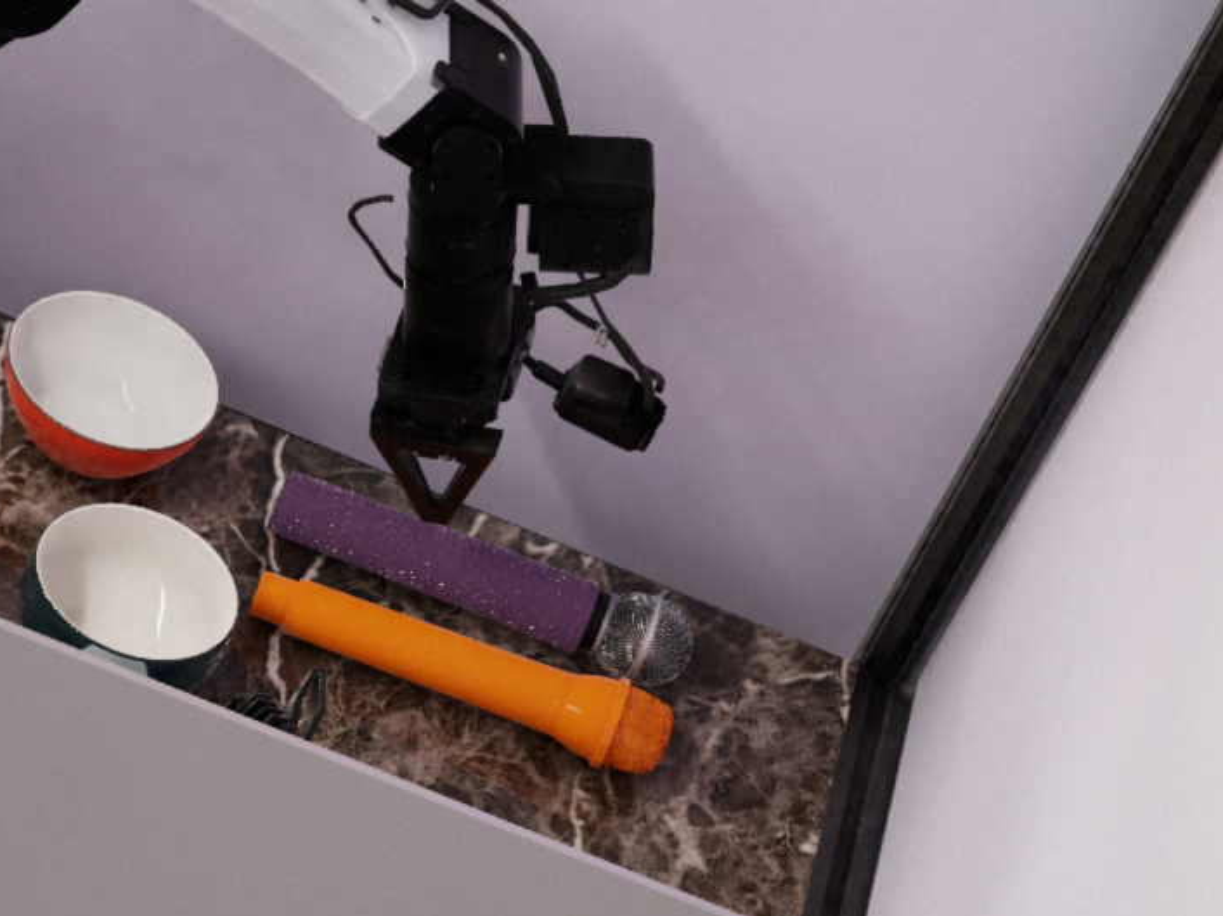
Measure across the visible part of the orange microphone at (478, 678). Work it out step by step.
Real size ≈ 23.6 cm
Edges: (251, 603), (668, 742)
Size in pixels = sqrt((668 - 251)^2 + (742 - 603)^2) = 440 px
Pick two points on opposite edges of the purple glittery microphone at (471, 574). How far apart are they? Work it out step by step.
Real size ≈ 24.0 cm
Edges: (277, 501), (690, 656)
Size in pixels = sqrt((690 - 277)^2 + (656 - 501)^2) = 441 px
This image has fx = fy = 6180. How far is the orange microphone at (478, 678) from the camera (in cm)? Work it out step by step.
Distance from the camera = focal length * real size / size in pixels = 6180 * 23.6 / 440 = 331.5 cm
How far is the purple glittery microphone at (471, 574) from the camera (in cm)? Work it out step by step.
Distance from the camera = focal length * real size / size in pixels = 6180 * 24.0 / 441 = 336.3 cm
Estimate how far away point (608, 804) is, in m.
3.330
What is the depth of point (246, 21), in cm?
309.1
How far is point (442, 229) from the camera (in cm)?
319.4
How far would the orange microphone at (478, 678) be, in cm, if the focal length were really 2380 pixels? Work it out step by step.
Distance from the camera = focal length * real size / size in pixels = 2380 * 23.6 / 440 = 127.7 cm
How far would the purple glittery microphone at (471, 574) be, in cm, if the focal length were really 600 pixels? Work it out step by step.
Distance from the camera = focal length * real size / size in pixels = 600 * 24.0 / 441 = 32.7 cm
